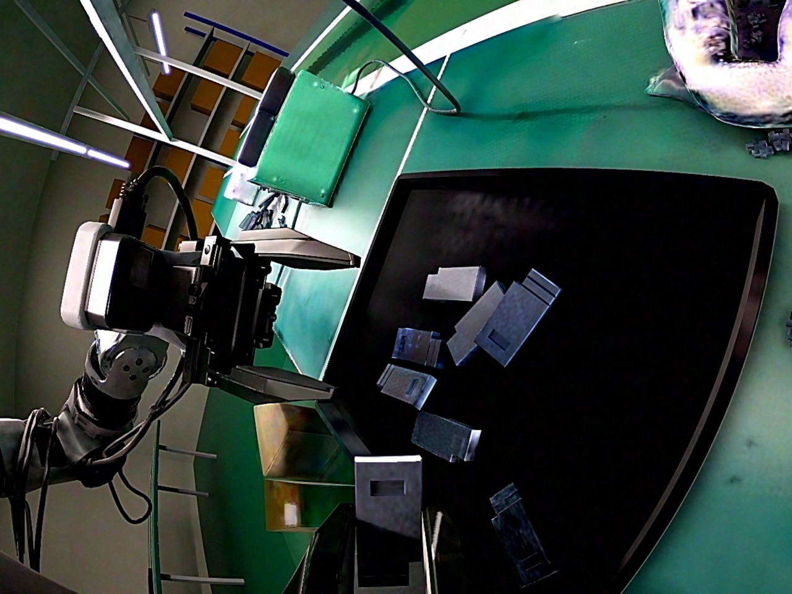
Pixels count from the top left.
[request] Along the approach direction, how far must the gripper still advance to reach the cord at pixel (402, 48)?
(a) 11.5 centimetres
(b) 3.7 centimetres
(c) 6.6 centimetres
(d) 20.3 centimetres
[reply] a
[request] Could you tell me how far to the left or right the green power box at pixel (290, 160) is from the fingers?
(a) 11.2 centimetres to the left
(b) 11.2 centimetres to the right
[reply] a
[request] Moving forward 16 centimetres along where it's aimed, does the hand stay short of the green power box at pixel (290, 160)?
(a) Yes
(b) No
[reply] a
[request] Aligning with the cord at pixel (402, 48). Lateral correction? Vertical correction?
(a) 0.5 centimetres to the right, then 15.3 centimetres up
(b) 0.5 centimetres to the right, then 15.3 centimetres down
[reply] a
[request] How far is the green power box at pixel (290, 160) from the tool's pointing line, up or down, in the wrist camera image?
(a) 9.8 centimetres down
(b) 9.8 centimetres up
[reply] b
